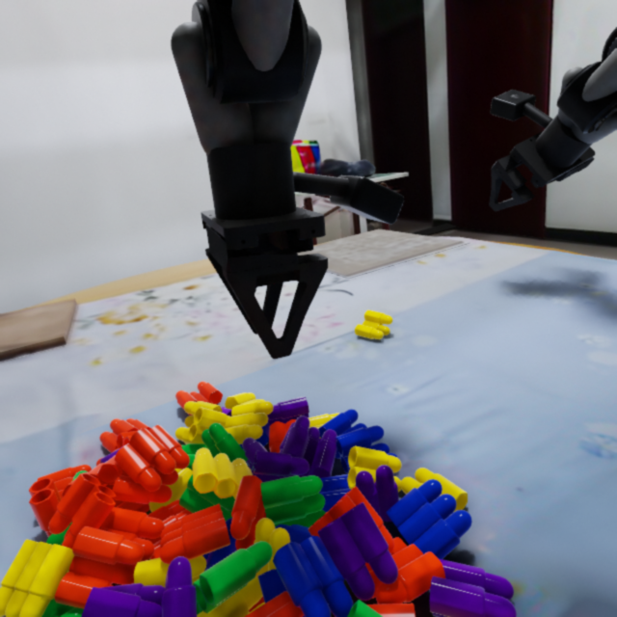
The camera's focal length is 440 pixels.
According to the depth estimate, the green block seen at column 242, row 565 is 221 mm from the camera.
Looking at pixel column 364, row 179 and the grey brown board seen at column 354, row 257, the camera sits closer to pixel column 364, row 179.
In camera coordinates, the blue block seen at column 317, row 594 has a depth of 207 mm.
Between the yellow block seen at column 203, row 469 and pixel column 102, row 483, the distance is 80 mm.
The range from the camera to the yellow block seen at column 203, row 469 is 289 mm.
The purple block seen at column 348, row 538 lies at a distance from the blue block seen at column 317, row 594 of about 30 mm.
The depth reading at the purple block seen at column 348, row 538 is 227 mm.
